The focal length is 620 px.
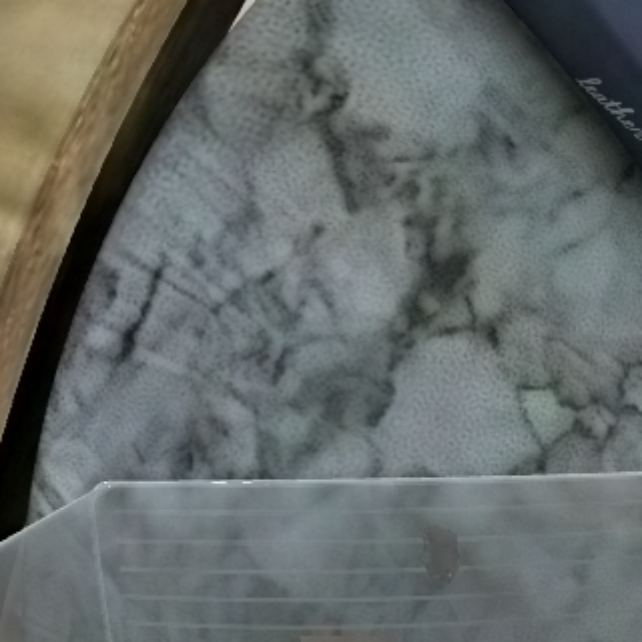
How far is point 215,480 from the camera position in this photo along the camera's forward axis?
7.22 inches

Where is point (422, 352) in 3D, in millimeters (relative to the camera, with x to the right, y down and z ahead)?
(30, 9, 184)

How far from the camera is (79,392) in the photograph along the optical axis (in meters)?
0.18

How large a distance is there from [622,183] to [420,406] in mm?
99

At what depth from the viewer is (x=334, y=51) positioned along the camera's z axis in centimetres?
18.8

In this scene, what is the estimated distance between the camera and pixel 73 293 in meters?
0.20

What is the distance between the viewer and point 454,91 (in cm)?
18.6

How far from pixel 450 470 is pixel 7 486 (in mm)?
152

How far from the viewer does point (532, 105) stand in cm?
18.6

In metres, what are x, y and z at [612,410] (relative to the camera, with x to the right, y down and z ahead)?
(0.093, 0.026, 0.182)

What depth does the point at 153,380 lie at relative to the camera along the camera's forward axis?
18.5 centimetres

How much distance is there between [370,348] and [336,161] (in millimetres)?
58

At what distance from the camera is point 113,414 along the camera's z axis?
7.28 inches

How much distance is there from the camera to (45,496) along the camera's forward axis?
0.605 ft

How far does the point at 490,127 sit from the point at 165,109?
0.12 meters

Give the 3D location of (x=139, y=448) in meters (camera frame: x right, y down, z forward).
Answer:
(-0.056, 0.038, 0.184)

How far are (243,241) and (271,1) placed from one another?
0.08 m

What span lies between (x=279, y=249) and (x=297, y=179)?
22 millimetres
